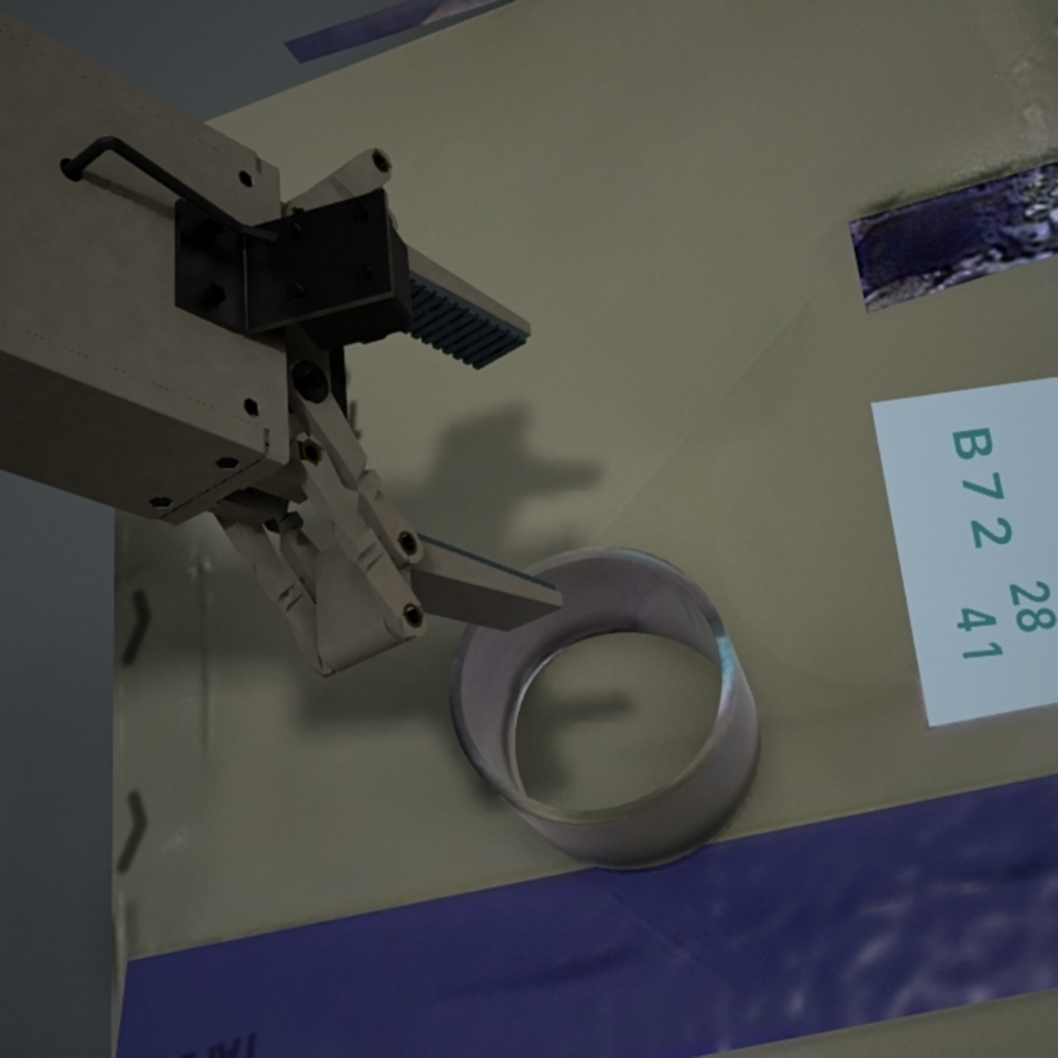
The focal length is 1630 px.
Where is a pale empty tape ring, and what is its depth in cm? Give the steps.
Pixel: (623, 604)
Opposite edges: (512, 809), (714, 606)
Apparent size = sqrt((714 - 512)^2 + (809 - 606)^2) = 286 px
Actual size: about 8.3 cm
Distance from the camera = focal length * actual size / apparent size = 1630 * 8.3 / 286 = 47.3 cm
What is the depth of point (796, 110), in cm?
60.2
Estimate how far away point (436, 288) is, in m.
0.44
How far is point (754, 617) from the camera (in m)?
0.53
